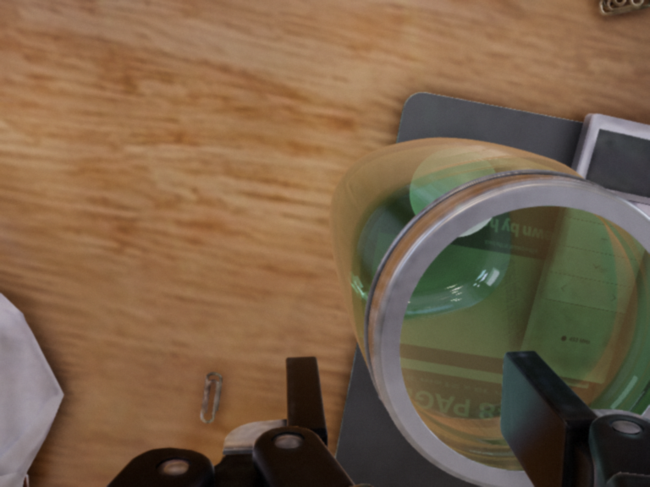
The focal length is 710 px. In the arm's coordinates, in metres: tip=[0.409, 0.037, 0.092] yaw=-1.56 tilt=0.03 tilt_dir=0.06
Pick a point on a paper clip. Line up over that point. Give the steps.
Paper clip: at (208, 384)
Spot straight below the gripper: (396, 360)
Offset right in the image ~ -0.068 m
Offset up in the image ~ -0.078 m
Image right, in the arm's axes = (cos(yaw), sin(yaw)) = (cos(-1.56), sin(-1.56)) = (0.011, -1.000)
Image up, in the arm's axes = (-sin(yaw), cos(yaw)) = (1.000, 0.011)
Move = offset right * image right + offset up * image up = -0.068 * (0.011, -1.000) + (-0.078) * (1.000, 0.011) = (-0.079, 0.067) m
New position = tip + move = (0.409, 0.037) + (-0.079, 0.067) = (0.330, 0.104) m
Length of the move = sqrt((-0.079)**2 + 0.067**2) = 0.104 m
Lined up to begin with (within 0.02 m)? 0.104 >= 0.02, so no
